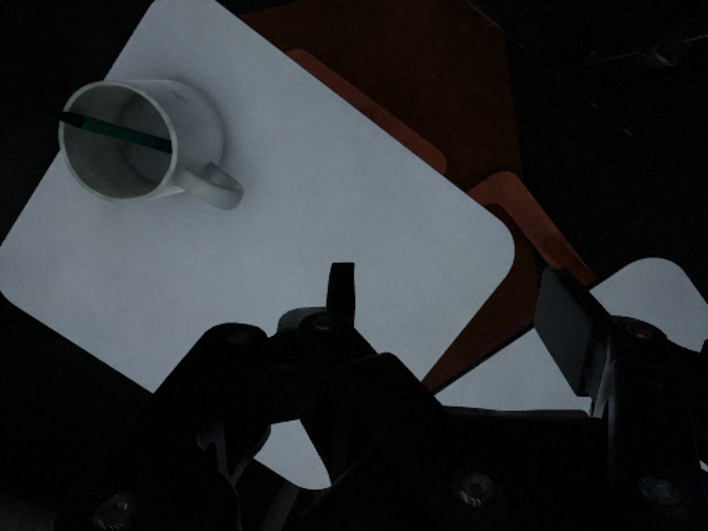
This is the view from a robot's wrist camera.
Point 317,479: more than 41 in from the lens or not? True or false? false
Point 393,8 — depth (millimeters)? ~1031 mm
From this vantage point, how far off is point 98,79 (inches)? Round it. ~43 in
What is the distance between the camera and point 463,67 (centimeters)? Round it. ~106 cm
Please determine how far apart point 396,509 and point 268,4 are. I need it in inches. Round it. ~44 in
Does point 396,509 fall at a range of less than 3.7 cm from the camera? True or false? false
